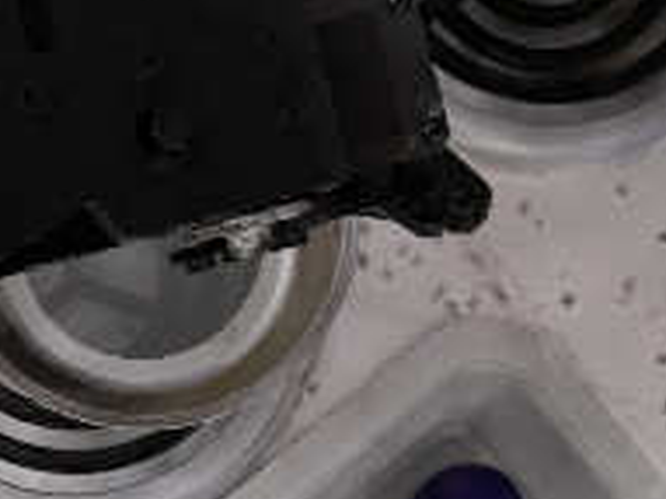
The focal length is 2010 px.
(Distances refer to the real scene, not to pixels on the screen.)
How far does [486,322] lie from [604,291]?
3.6cm

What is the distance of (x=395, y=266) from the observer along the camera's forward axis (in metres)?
0.571

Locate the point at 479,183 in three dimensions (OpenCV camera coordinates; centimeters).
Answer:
(2.9, -1.3, 40.4)

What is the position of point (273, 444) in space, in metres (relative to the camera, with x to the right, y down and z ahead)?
(-0.016, 0.054, 0.560)

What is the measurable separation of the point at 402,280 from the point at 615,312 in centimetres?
6.0

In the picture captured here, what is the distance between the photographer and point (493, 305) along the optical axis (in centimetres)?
57.3

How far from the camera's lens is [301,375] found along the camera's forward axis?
56.4 cm

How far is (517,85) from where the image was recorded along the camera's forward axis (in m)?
0.564

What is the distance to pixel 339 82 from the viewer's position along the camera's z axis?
0.324 meters

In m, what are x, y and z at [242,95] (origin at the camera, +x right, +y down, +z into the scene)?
(-0.013, -0.021, 0.278)

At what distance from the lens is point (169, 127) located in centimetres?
26.3

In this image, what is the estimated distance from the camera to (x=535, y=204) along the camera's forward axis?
578mm

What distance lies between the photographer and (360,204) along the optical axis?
0.320 metres

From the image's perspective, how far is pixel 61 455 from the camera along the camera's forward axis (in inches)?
21.06
